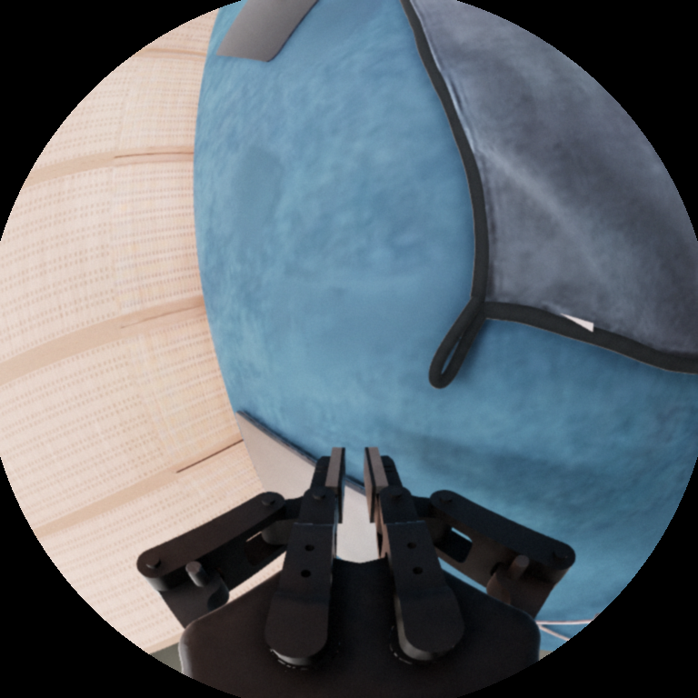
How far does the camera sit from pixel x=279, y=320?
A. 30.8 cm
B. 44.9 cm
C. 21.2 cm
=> C
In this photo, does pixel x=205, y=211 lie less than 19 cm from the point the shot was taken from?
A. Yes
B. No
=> B
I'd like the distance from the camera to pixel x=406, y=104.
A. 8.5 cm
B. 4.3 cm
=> A
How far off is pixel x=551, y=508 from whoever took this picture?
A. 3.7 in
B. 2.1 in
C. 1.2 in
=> A
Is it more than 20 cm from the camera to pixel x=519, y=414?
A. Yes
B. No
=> B
